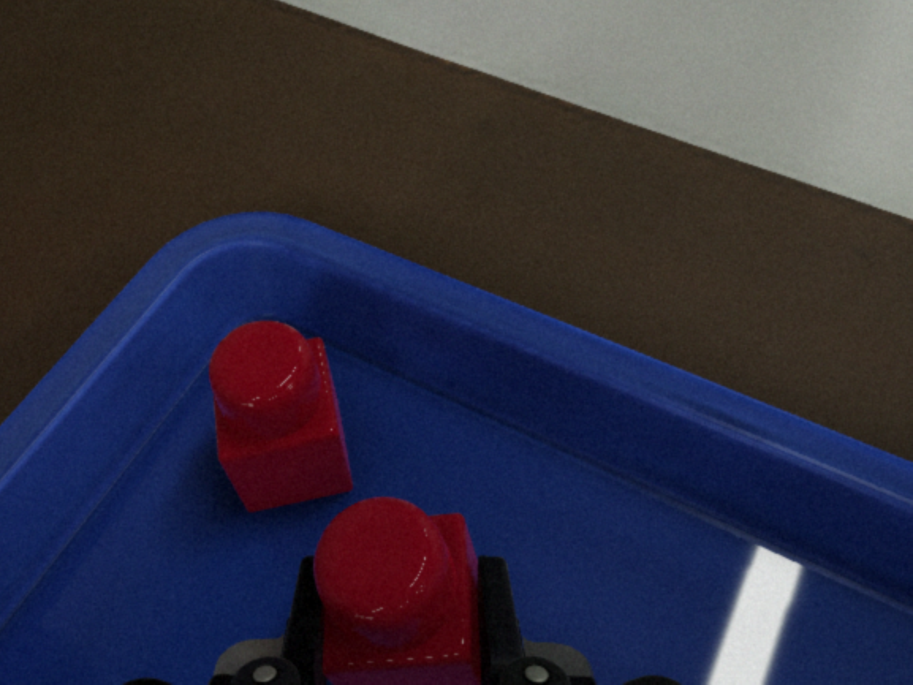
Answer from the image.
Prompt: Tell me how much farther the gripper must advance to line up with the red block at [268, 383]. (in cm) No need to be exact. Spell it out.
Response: two centimetres

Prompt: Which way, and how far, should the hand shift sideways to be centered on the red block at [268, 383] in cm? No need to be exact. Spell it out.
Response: three centimetres left

